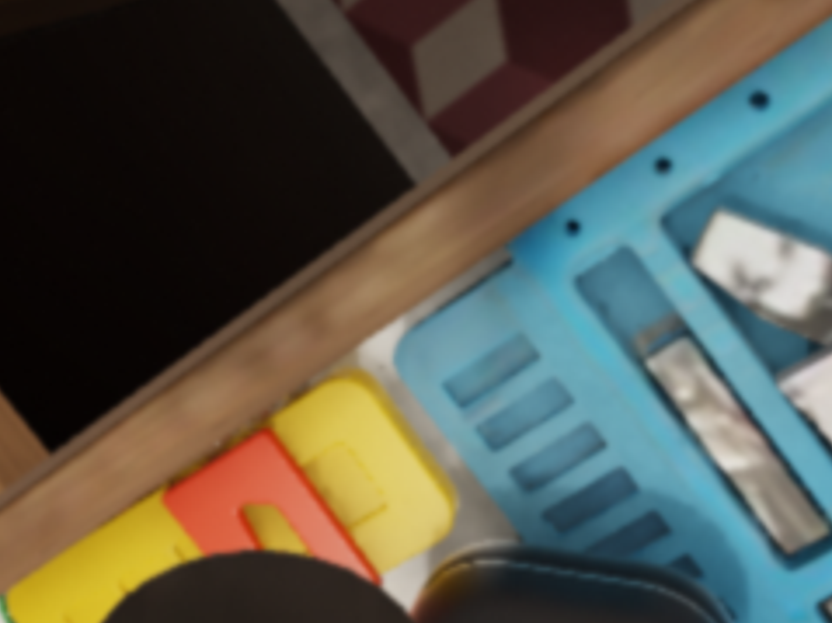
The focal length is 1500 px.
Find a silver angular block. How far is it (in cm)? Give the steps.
Location: (802, 273)
Edges: (767, 320), (807, 240)
Span in pixels = √((807 - 767)² + (320 - 240)²) = 89 px
Physical span ≈ 1.3 cm
Depth = focal length · physical span / span in pixels = 1500 · 1.3 / 89 = 21.9 cm
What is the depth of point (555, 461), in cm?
24.3
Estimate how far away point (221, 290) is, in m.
0.64
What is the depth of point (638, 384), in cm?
23.1
